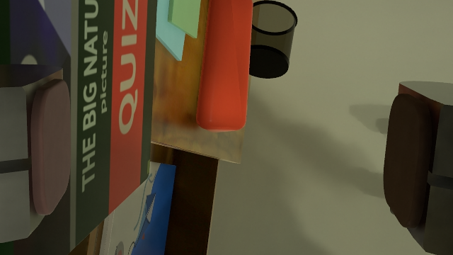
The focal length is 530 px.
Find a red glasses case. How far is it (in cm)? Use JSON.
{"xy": [228, 39], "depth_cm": 59.6}
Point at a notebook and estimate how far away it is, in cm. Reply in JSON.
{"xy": [106, 226], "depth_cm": 68.1}
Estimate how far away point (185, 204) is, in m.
0.975
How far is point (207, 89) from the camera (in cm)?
59.1
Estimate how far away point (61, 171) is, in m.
0.134
